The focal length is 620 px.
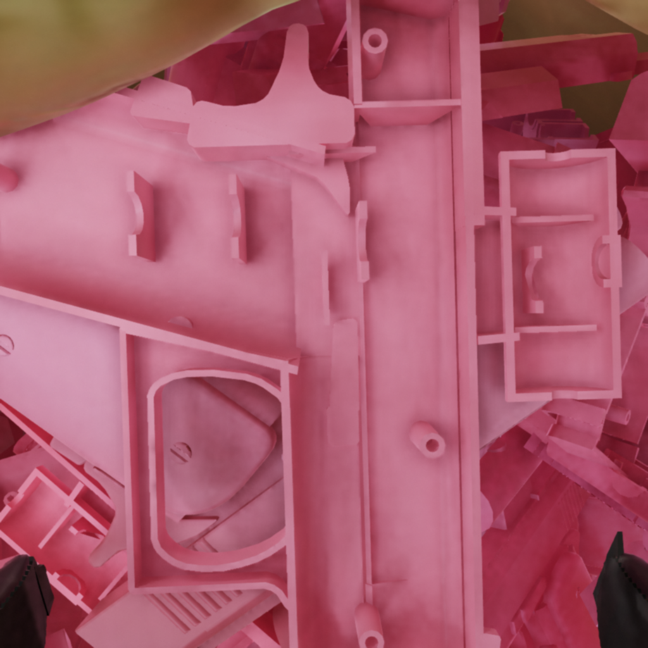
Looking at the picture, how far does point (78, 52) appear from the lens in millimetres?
91

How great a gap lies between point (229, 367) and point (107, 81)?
0.052 m

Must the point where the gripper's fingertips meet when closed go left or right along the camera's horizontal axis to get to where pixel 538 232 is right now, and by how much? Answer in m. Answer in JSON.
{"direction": "right", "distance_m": 0.041}

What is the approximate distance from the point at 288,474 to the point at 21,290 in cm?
5.8

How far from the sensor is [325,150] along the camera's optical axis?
0.113 metres

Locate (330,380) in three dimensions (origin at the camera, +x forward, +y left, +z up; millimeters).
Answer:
(121, -1, -11)

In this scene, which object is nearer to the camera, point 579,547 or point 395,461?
point 395,461

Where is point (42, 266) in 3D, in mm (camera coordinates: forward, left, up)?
(121, 55, 11)

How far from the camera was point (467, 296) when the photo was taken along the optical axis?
110 mm

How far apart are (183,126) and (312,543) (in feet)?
0.269

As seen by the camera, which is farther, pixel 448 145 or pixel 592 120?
pixel 592 120

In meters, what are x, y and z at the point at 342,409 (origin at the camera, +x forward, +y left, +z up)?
(0.120, -0.004, -0.017)

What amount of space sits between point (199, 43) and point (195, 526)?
95 mm

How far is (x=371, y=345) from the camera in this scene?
4.80 inches

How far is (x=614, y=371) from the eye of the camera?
4.36 inches

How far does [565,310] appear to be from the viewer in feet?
0.388

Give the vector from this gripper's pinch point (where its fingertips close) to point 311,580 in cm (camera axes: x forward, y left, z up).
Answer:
(2.0, 0.3, -0.8)

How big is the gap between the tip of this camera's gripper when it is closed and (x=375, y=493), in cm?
2.6

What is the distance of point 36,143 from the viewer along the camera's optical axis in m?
0.122

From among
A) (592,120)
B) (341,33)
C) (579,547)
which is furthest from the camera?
(592,120)

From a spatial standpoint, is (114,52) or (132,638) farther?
(132,638)

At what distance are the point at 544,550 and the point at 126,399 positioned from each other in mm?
179

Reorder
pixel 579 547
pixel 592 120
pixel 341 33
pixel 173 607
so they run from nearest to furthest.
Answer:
1. pixel 173 607
2. pixel 341 33
3. pixel 579 547
4. pixel 592 120

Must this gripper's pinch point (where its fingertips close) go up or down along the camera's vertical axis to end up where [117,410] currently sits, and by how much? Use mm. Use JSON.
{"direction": "up", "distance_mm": 23}

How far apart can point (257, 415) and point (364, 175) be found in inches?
2.08

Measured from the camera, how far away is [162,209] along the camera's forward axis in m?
0.123

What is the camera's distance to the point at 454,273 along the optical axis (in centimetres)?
11.8
